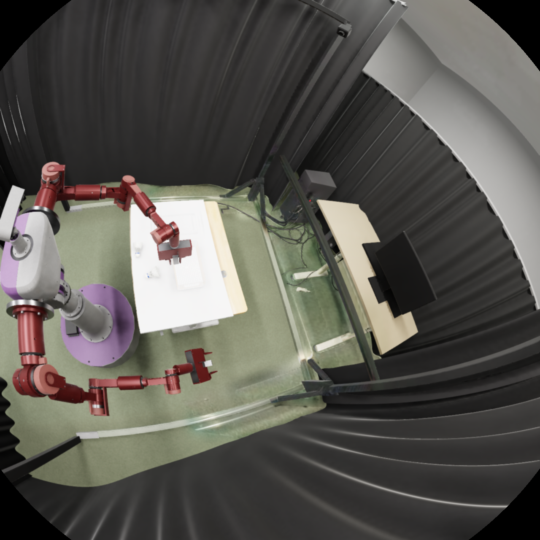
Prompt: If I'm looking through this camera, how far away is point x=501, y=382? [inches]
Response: 22.4 inches

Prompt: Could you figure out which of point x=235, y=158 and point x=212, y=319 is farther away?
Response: Point x=235, y=158

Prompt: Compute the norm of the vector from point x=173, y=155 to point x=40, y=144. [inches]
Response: 54.2 inches

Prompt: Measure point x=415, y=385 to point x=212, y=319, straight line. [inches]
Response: 44.4 inches

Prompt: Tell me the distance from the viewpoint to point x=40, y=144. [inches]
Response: 43.4 inches

